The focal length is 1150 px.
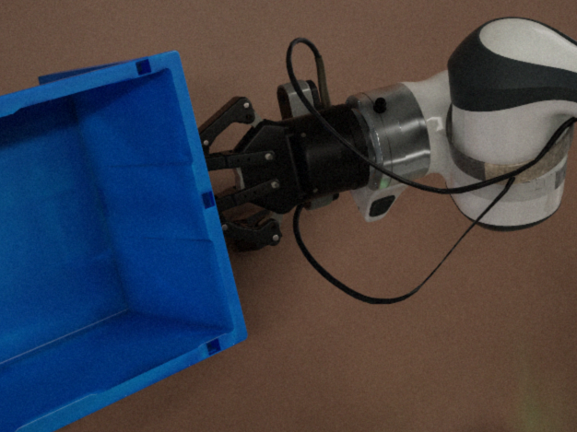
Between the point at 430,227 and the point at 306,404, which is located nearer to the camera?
the point at 306,404

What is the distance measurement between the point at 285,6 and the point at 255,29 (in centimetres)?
5.2

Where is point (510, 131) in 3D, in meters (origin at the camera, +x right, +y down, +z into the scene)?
(0.174, -0.067, 0.909)

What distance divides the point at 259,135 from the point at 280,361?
1.077 ft

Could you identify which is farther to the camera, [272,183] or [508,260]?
[508,260]

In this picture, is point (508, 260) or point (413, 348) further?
point (508, 260)

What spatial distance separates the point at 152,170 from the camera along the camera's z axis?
0.955m

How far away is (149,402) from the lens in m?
1.124

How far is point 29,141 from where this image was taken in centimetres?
98.4

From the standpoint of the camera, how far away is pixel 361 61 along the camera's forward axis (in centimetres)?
134.3

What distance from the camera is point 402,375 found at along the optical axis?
133.5 centimetres

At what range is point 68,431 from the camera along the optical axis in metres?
1.068

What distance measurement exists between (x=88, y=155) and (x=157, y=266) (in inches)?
4.69

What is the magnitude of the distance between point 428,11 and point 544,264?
14.39 inches

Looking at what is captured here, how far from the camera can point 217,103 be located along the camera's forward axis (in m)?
1.209

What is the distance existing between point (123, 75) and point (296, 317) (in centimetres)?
45.4

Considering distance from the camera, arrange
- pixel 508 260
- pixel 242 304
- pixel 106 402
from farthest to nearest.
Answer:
1. pixel 508 260
2. pixel 242 304
3. pixel 106 402

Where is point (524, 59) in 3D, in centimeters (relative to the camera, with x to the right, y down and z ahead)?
(18.0, -12.0, 88.7)

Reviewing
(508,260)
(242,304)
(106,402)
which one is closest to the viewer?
(106,402)

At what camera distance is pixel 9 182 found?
97.3 cm

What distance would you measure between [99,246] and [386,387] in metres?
0.438

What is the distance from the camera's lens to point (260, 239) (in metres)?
1.002

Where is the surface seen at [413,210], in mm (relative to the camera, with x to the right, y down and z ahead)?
(149, -7, 1371)
